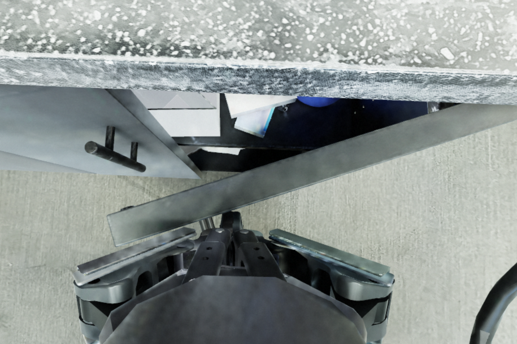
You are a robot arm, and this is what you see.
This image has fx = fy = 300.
(1) To point the jaws dead-on at the white box at (252, 123), how much should they move horizontally and vertically in the gripper frame?
A) right: 3.9 centimeters / up: 6.7 centimeters
B) left: 3.9 centimeters / up: 6.7 centimeters
C) right: 3.9 centimeters / down: 6.7 centimeters
D) left: 3.9 centimeters / down: 6.7 centimeters
Solution: A
(2) Which one, up or down in the camera frame, makes the tool point straight at the point at (402, 113)?
A) down
B) up
Solution: B
(3) How far forward along the approach axis does the point at (142, 131) sit relative to the gripper's fingertips?
A) 13.1 centimeters
B) 9.1 centimeters
C) 6.3 centimeters
D) 4.4 centimeters
Solution: A
(4) For alignment with the point at (142, 131), how much vertical motion in the tool frame does the gripper need?
A) up: 6.0 centimeters
B) down: 6.0 centimeters
Solution: A
